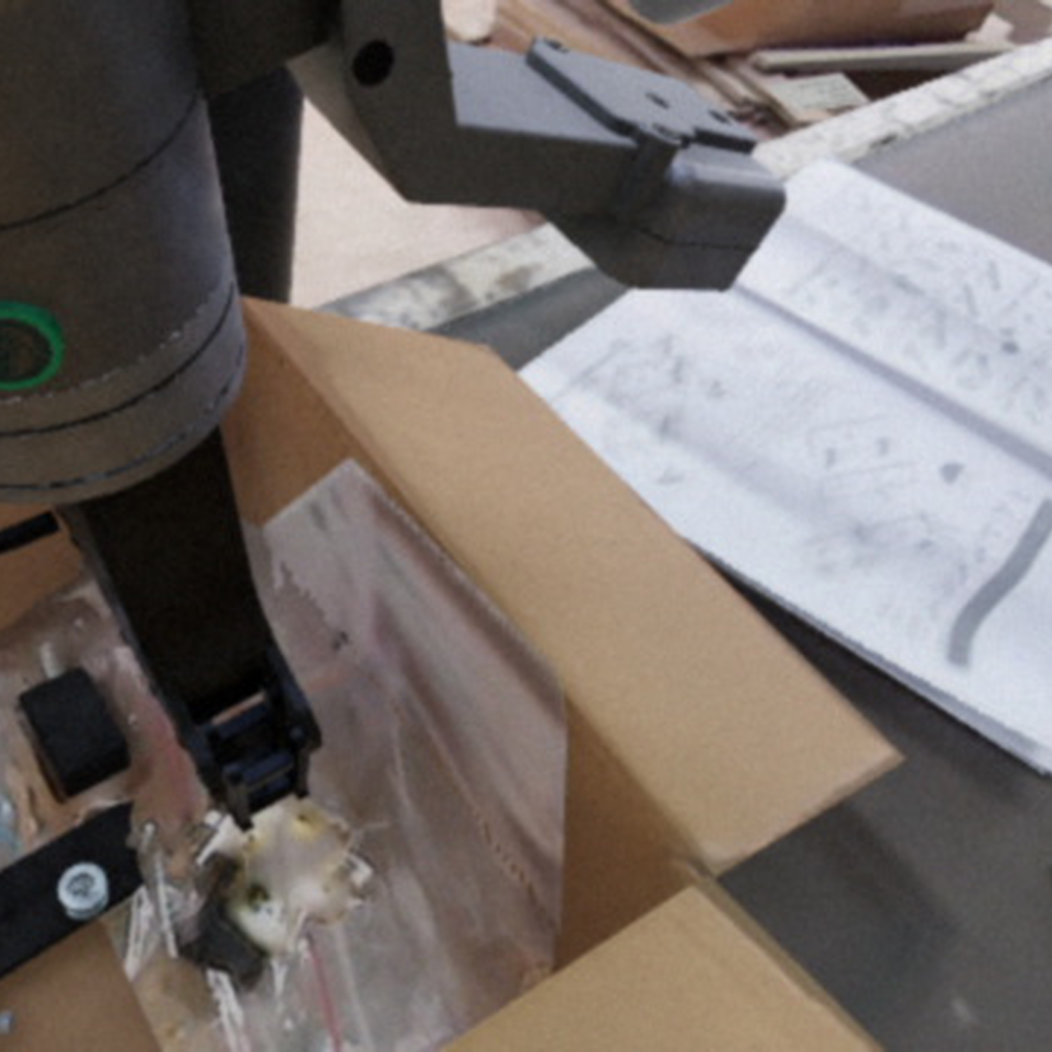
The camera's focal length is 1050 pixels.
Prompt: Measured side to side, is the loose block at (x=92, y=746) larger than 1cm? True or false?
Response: True

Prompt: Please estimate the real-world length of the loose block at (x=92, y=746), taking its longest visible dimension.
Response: close to 4.0cm

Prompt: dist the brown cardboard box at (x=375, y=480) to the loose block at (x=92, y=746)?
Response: Best guess: 13.5cm.

